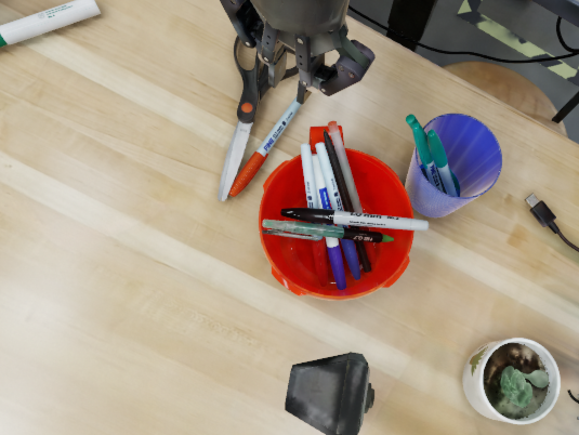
Question: From this vantage point, how far off is the spot at pixel 229,201?
Answer: I'd estimate 57.2 centimeters.

Question: what depth is the spot at pixel 321,42 at
Answer: That's 45.0 centimeters.

Question: If I'm looking through this camera, how far away is the spot at pixel 498,193?
Answer: About 57.5 centimeters.

Question: Estimate depth: the white patterned pot at 525,376.
Answer: Its depth is about 47.7 centimeters.

Question: How far is the spot at pixel 321,42 to the spot at pixel 543,284?
Answer: It comes to 33.3 centimeters.

Question: What's the camera depth reading for the spot at pixel 543,284?
Answer: I'd estimate 54.5 centimeters.

